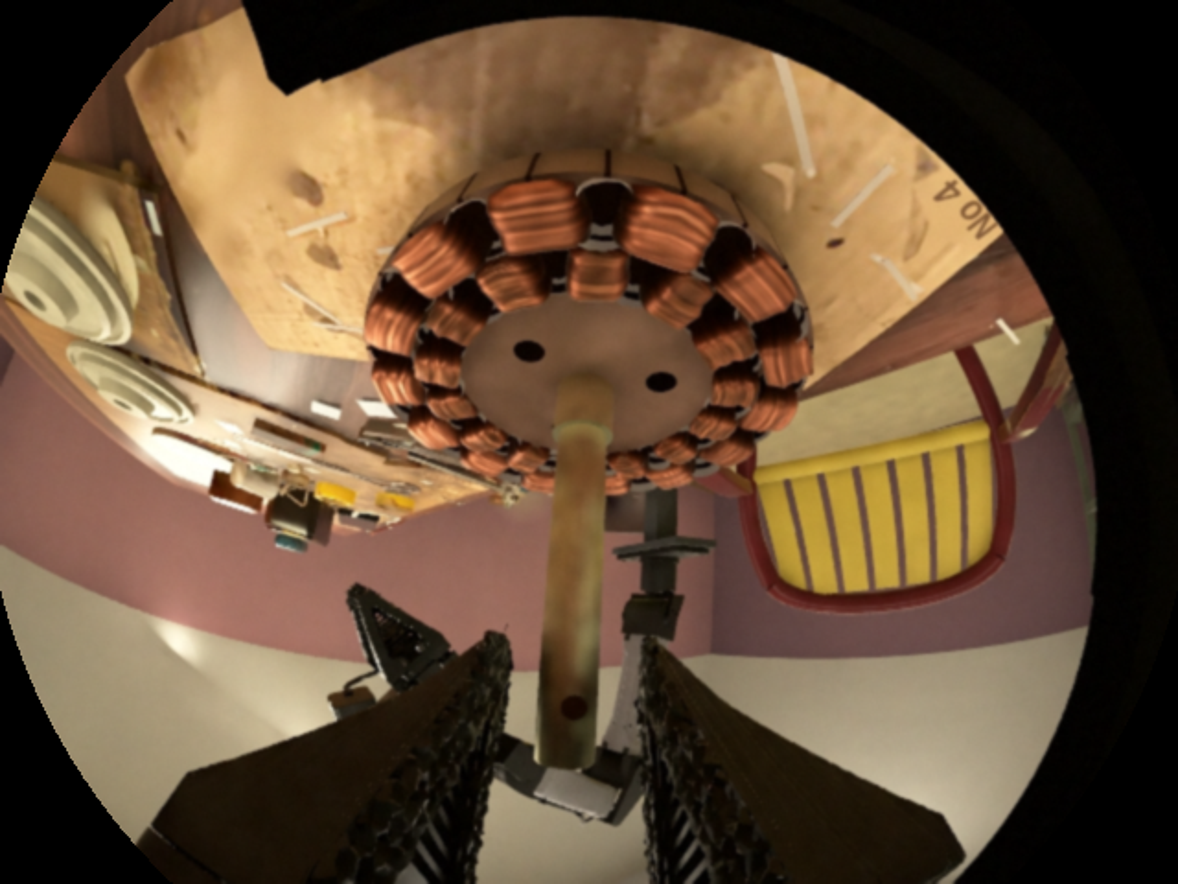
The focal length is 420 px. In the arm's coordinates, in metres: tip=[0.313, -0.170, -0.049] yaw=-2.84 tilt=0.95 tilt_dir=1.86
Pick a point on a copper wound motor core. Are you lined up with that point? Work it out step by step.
Copper wound motor core: at (672, 293)
Going straight down, the gripper lands at: (577, 605)
Error right in the image ≈ 0.015 m
Error up in the image ≈ 0.035 m
Image right, in the arm's axes = (cos(yaw), sin(yaw)) = (cos(-2.84), sin(-2.84)) = (-0.955, -0.297)
Image up, in the arm's axes = (-sin(yaw), cos(yaw)) = (0.297, -0.955)
Move = error right × image right + error up × image up = 0.015 × (-0.955, -0.297) + 0.035 × (0.297, -0.955) = (-0.004, -0.038) m
Target = tip + move = (0.313, -0.170) + (-0.004, -0.038) = (0.309, -0.208) m
Distance to move = √((-0.004)² + (-0.038)²) = 0.038 m
Lined up (within 0.02 m)? 0.038 ≥ 0.02, so no
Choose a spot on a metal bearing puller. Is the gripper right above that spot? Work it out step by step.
Metal bearing puller: at (370, 433)
Going straight down, the gripper lands at: (577, 605)
Error right in the image ≈ -0.138 m
Error up in the image ≈ -0.119 m, ignoring height (the point only appears above the landing spot because of the viewpoint)
Image right, in the arm's axes = (cos(yaw), sin(yaw)) = (cos(-2.84), sin(-2.84)) = (-0.955, -0.297)
Image up, in the arm's axes = (-sin(yaw), cos(yaw)) = (0.297, -0.955)
Move = error right × image right + error up × image up = -0.138 × (-0.955, -0.297) + (-0.119) × (0.297, -0.955) = (0.096, 0.155) m
Target = tip + move = (0.313, -0.170) + (0.096, 0.155) = (0.409, -0.015) m
Distance to move = √(0.096² + 0.155²) = 0.182 m
Lined up (within 0.02 m)? 0.182 ≥ 0.02, so no
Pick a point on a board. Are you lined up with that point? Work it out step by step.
Board: at (153, 334)
Going straight down, the gripper lands at: (577, 605)
Error right in the image ≈ -0.242 m
Error up in the image ≈ -0.006 m, ignoring height (the point only appears above the landing spot because of the viewpoint)
Image right, in the arm's axes = (cos(yaw), sin(yaw)) = (cos(-2.84), sin(-2.84)) = (-0.955, -0.297)
Image up, in the arm's axes = (-sin(yaw), cos(yaw)) = (0.297, -0.955)
Move = error right × image right + error up × image up = -0.242 × (-0.955, -0.297) + (-0.006) × (0.297, -0.955) = (0.229, 0.078) m
Target = tip + move = (0.313, -0.170) + (0.229, 0.078) = (0.542, -0.092) m
Distance to move = √(0.229² + 0.078²) = 0.242 m
Lined up (within 0.02 m)? 0.242 ≥ 0.02, so no
